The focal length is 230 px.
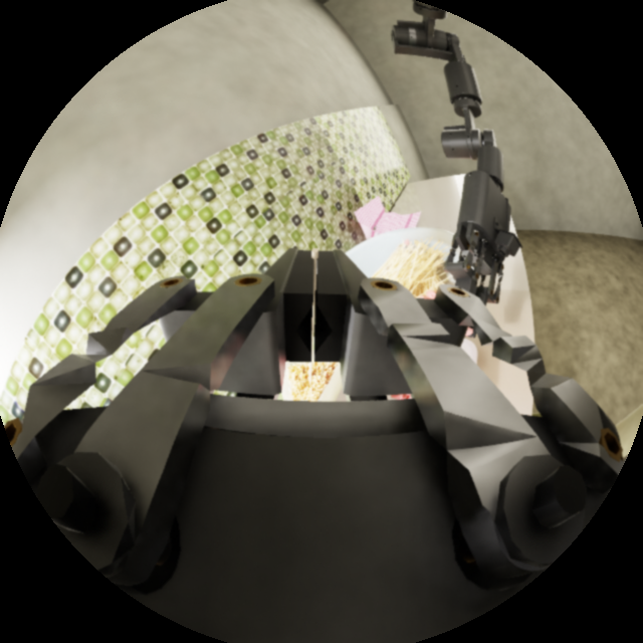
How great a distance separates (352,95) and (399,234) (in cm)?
92.6

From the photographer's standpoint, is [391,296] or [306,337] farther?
[306,337]

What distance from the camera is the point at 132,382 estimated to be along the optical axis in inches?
0.74

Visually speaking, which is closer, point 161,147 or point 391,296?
point 391,296

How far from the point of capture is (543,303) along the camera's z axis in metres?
0.944

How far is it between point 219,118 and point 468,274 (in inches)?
24.21

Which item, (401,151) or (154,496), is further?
(401,151)

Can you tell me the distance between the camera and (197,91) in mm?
295

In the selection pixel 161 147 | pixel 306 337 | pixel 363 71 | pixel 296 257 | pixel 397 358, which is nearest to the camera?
pixel 397 358

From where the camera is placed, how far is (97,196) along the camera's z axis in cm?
22.2

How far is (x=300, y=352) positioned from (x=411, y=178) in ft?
5.088

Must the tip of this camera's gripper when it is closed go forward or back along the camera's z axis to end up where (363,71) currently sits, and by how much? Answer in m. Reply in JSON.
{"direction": "forward", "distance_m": 0.732}

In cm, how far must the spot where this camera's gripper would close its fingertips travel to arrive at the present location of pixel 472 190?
26.4

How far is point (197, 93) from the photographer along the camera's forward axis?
29.8cm

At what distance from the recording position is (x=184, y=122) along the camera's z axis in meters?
0.304

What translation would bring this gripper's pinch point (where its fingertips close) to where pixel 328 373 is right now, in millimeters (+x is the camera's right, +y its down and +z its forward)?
(12, 89, 186)

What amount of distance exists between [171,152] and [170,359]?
20.98 inches

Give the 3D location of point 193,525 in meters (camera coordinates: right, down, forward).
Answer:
(-0.010, 0.017, 0.011)

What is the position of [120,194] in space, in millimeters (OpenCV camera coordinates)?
(-361, -228, 255)

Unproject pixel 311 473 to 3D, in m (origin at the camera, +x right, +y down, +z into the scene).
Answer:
(-0.001, 0.014, 0.018)

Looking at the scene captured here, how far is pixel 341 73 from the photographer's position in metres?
0.680

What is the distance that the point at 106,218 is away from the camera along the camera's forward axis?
9.72 inches

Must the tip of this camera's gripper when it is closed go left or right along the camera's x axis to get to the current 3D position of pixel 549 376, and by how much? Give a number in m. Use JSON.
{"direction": "right", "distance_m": 0.042}

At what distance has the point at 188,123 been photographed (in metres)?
0.312

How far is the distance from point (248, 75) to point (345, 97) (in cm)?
56.5

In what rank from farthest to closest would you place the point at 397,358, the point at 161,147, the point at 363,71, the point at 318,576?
the point at 363,71 → the point at 161,147 → the point at 397,358 → the point at 318,576
